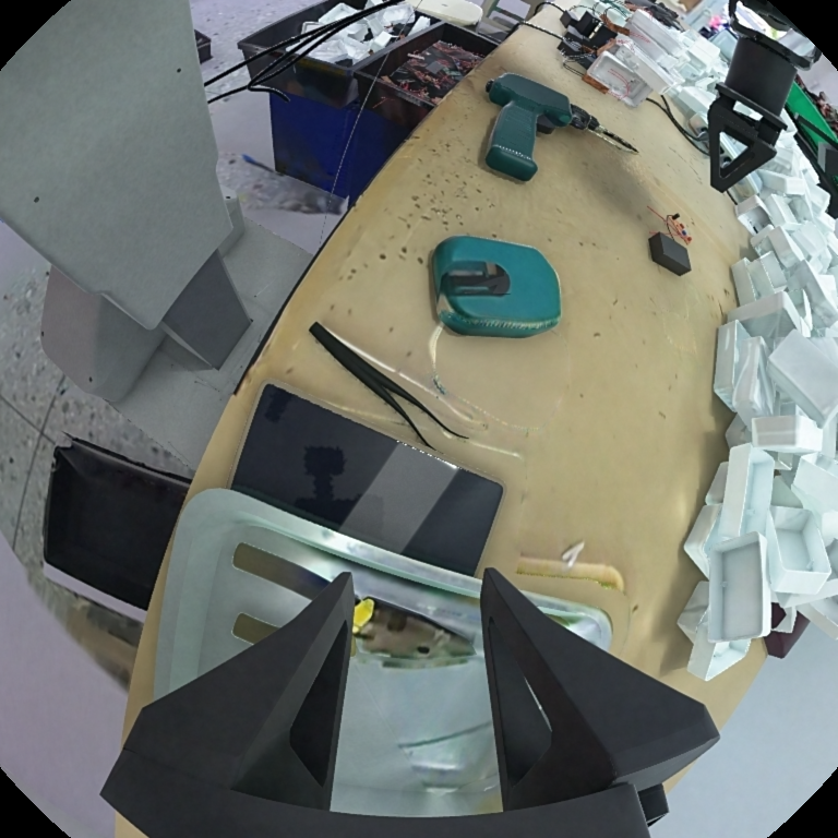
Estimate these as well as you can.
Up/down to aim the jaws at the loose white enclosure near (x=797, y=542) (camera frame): down
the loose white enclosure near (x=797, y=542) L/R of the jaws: right
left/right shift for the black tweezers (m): 0.024 to the left
